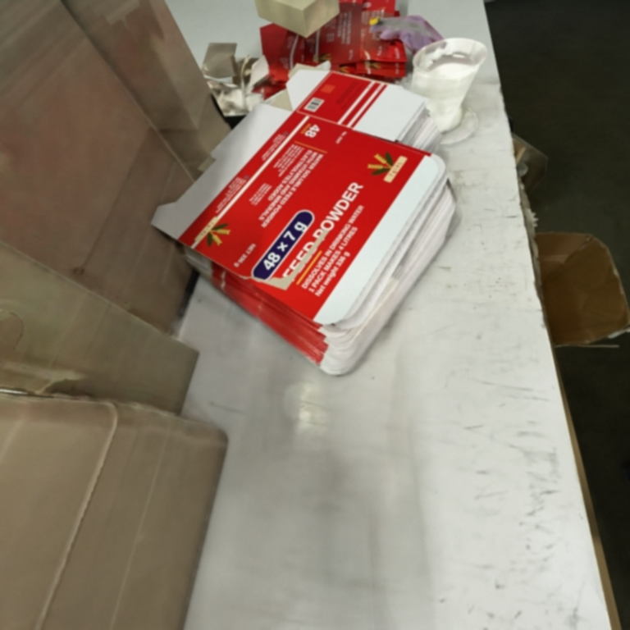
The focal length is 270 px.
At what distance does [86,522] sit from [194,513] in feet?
0.360

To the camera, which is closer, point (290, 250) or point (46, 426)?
point (46, 426)

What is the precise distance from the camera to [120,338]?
23.1 centimetres

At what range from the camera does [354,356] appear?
27.6 cm

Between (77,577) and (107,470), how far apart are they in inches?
2.03

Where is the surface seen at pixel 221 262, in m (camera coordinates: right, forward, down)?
(-0.098, 0.278, -0.055)

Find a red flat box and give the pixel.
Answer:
(275, 216)

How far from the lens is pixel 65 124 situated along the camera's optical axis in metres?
0.230

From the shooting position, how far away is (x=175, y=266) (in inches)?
13.76

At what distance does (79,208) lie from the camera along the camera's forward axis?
243mm

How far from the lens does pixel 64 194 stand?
23.2cm

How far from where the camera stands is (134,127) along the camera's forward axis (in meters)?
0.289

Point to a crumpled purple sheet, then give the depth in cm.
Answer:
(389, 29), 43.4 cm

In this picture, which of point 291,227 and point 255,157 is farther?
point 255,157

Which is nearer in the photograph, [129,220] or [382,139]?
[129,220]

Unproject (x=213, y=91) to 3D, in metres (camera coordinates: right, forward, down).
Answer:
(-0.192, 0.503, -0.424)

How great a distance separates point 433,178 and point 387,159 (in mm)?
56

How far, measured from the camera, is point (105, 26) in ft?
0.841

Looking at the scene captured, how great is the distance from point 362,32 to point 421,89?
0.799ft
